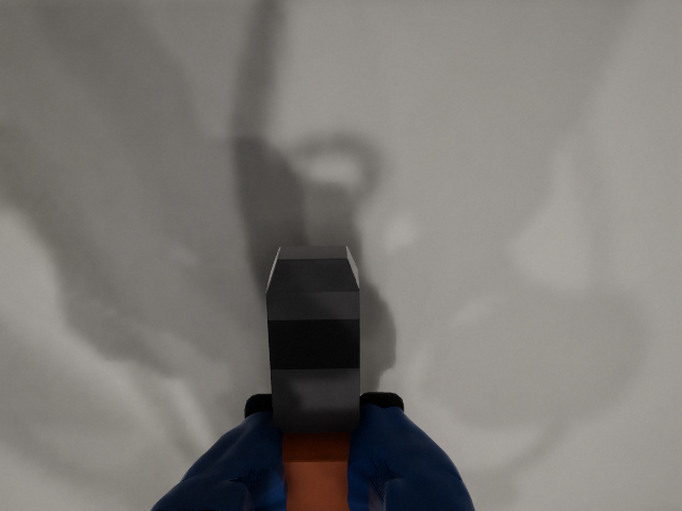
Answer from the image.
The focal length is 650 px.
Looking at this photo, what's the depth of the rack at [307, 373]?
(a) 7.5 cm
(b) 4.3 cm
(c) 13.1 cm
c
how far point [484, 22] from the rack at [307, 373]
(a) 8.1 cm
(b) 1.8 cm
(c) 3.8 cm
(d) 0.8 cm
a
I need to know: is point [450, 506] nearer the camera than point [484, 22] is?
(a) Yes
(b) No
a
